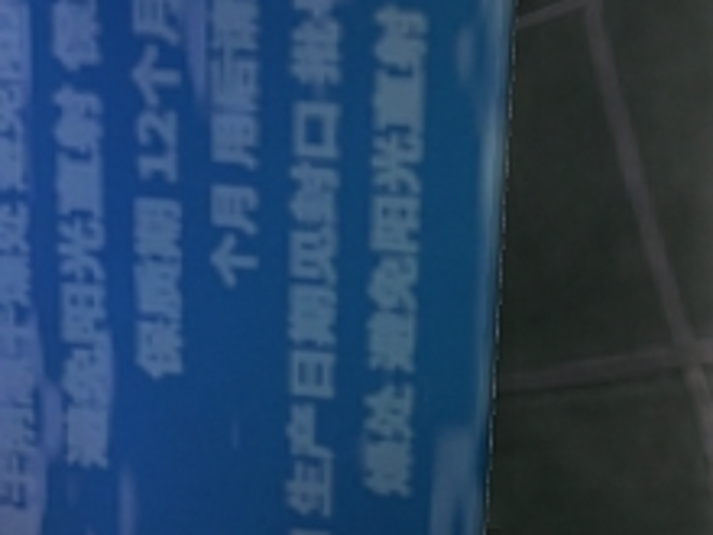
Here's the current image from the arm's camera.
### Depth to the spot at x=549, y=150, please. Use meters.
0.17 m, roughly.

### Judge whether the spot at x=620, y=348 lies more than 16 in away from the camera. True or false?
False

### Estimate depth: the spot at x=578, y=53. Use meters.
0.17 m, roughly.

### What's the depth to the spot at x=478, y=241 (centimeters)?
14 cm or so.

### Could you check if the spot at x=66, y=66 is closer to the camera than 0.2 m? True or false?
True

